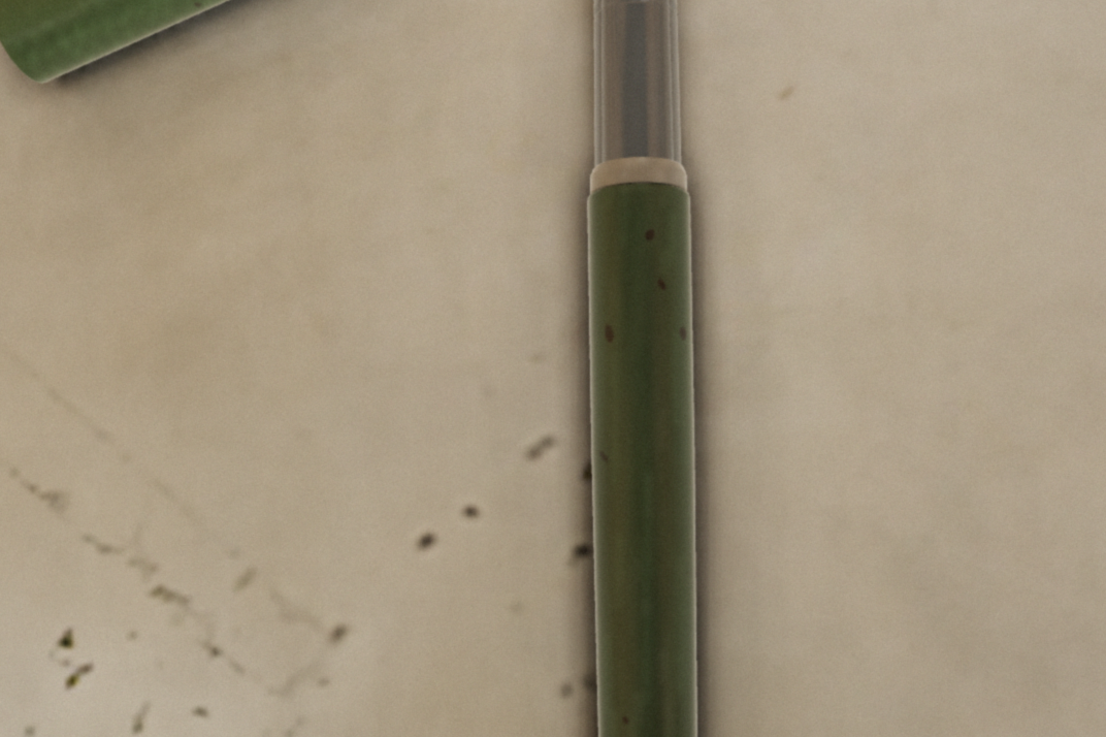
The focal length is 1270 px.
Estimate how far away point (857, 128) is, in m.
0.15
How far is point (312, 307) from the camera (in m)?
0.17
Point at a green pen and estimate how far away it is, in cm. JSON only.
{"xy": [649, 205], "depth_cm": 14.6}
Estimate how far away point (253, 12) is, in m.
0.17
